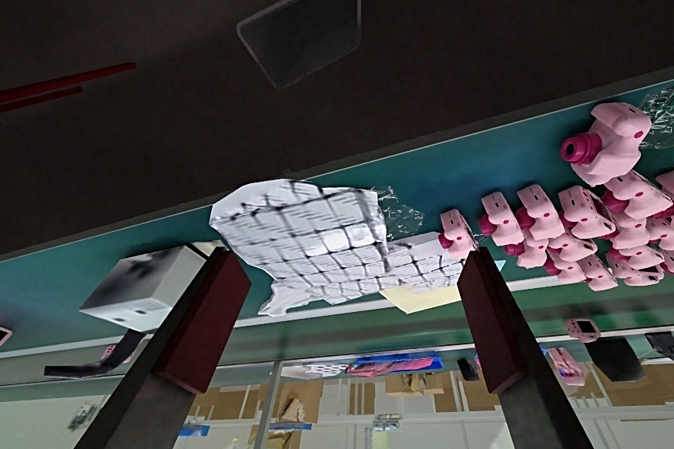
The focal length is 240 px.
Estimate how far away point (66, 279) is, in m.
0.546
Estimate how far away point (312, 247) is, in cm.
41.0
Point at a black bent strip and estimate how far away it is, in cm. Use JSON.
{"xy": [111, 360], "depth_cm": 46.5}
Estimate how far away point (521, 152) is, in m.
0.313
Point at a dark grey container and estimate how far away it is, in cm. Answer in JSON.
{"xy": [307, 19], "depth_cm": 79.9}
